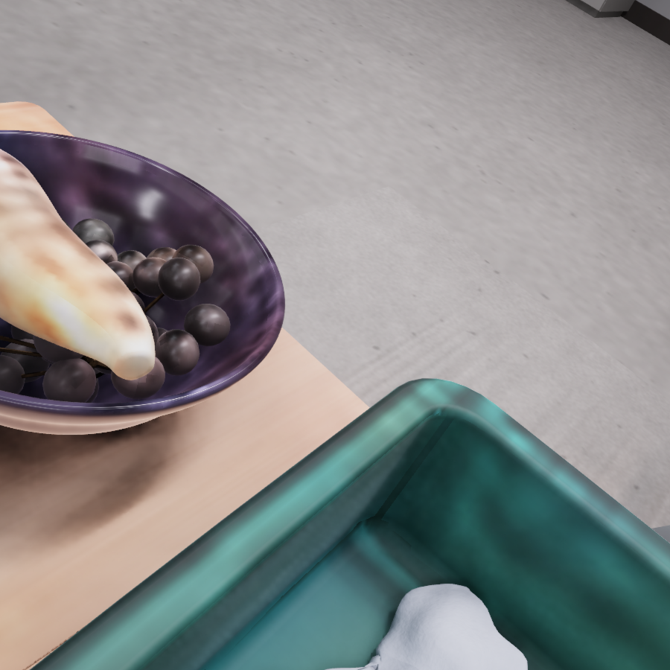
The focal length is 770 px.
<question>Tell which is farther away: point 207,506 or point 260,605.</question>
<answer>point 207,506</answer>
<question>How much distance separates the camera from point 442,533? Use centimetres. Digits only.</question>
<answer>30.5</answer>
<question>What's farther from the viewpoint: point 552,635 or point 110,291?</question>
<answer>point 552,635</answer>
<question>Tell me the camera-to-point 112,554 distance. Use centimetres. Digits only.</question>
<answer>27.4</answer>
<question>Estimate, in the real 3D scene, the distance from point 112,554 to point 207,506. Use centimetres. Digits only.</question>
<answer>4.2</answer>
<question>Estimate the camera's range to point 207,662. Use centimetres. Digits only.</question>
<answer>24.9</answer>
